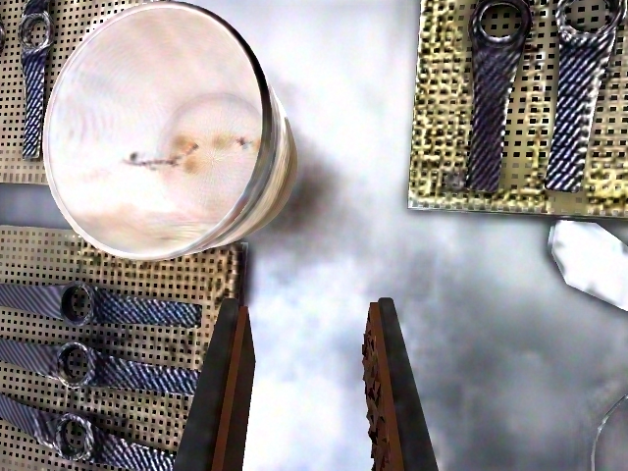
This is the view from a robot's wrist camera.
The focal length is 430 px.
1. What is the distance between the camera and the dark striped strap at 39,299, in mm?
The range from the camera to the dark striped strap at 39,299 is 363 millimetres.
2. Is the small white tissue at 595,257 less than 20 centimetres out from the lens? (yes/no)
No.
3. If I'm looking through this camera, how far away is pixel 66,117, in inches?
Measured from the camera, pixel 66,117 is 10.5 inches away.
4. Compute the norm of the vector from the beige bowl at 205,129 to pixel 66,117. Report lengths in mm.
The real-world distance between the beige bowl at 205,129 and pixel 66,117 is approximately 88 millimetres.
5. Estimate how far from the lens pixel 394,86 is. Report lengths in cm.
Relative to the camera, pixel 394,86 sits at a depth of 31.0 centimetres.
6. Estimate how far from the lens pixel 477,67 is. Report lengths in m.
From where the picture was taken, pixel 477,67 is about 0.278 metres away.
